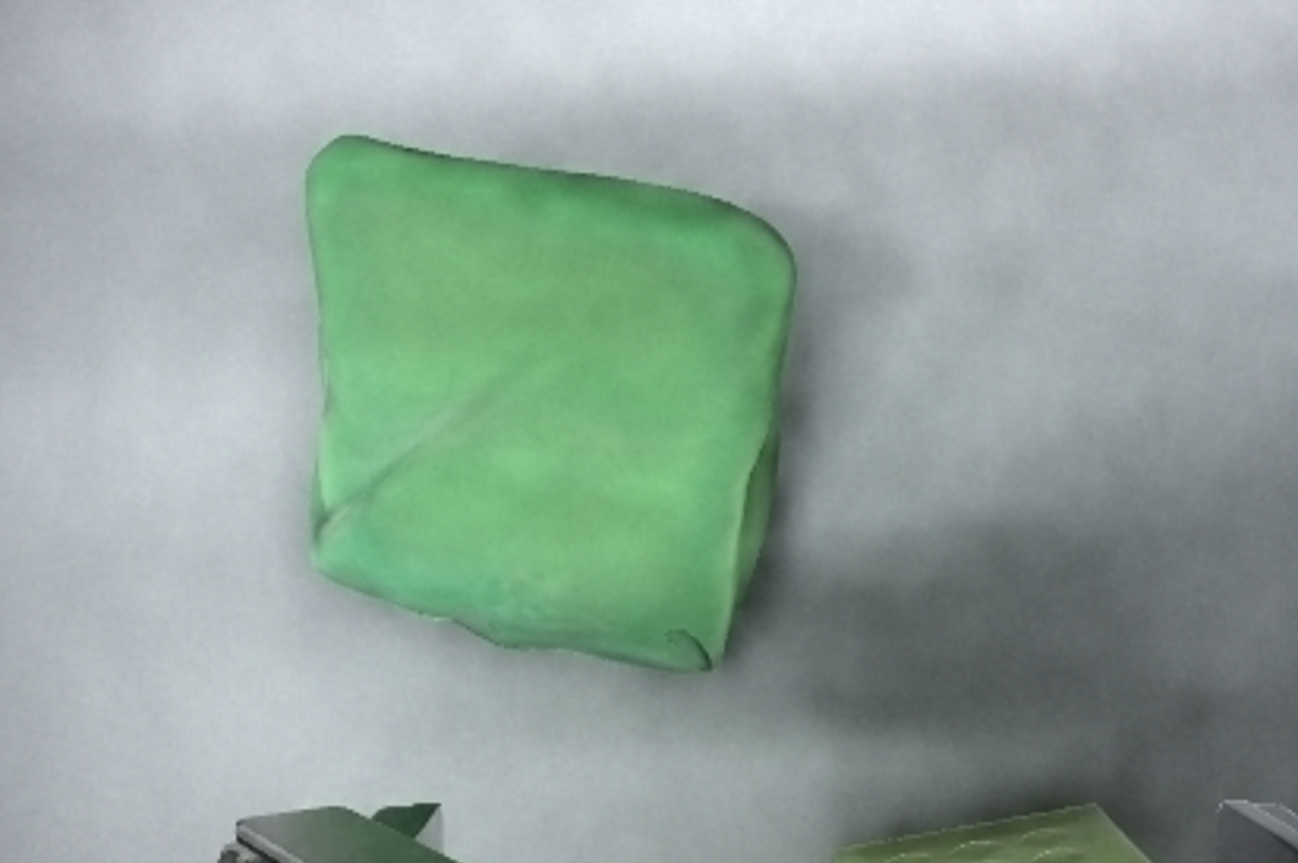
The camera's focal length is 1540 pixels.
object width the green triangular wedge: 79 millimetres
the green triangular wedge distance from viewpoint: 243 millimetres
